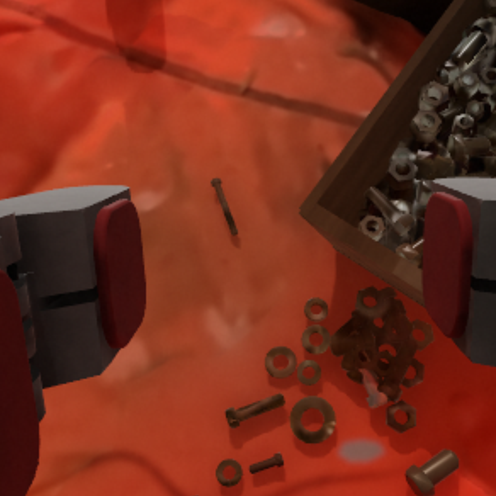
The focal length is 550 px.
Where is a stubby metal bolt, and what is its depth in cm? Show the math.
Location: (413, 474)
Edges: (411, 489), (456, 455)
Size in pixels = sqrt((456 - 411)^2 + (489 - 455)^2) = 56 px
Real size ≈ 2.1 cm
Depth = focal length * real size / size in pixels = 550 * 2.1 / 56 = 20.6 cm
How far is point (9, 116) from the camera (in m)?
0.263
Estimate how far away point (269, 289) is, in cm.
23.4
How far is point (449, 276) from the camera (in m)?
0.119
